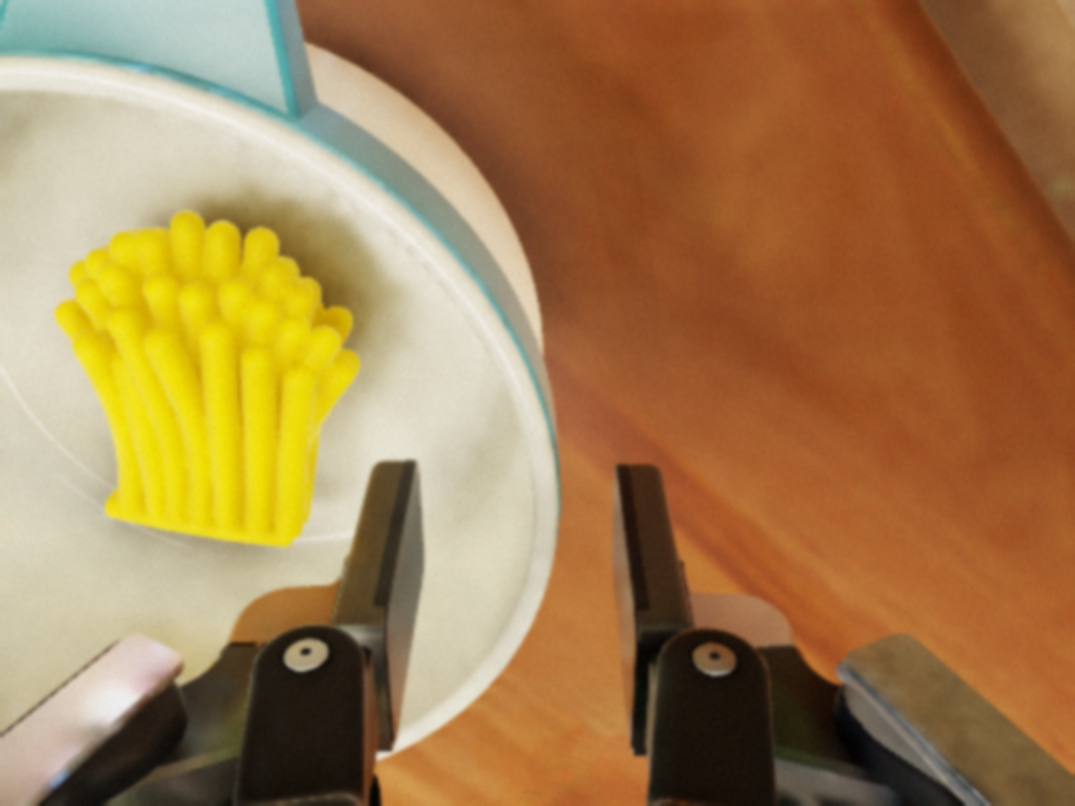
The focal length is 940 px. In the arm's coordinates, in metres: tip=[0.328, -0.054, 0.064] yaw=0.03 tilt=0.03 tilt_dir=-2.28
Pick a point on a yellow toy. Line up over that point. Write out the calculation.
Yellow toy: pixel (171, 332)
Spot straight below the gripper: (526, 382)
Gap right in the picture ≈ -0.059 m
Gap up in the picture ≈ 0.020 m
Picture right, in the arm's axes = (cos(yaw), sin(yaw)) = (cos(0.03), sin(0.03)) = (1.000, 0.030)
Picture up, in the arm's axes = (-sin(yaw), cos(yaw)) = (-0.030, 1.000)
Move = gap right × picture right + gap up × picture up = -0.059 × (1.000, 0.030) + 0.020 × (-0.030, 1.000) = (-0.060, 0.018) m
Target = tip + move = (0.328, -0.054) + (-0.060, 0.018) = (0.268, -0.036) m
Length of the move = √((-0.060)² + 0.018²) = 0.063 m
Lined up already (within 0.02 m)? 0.063 ≥ 0.02, so no
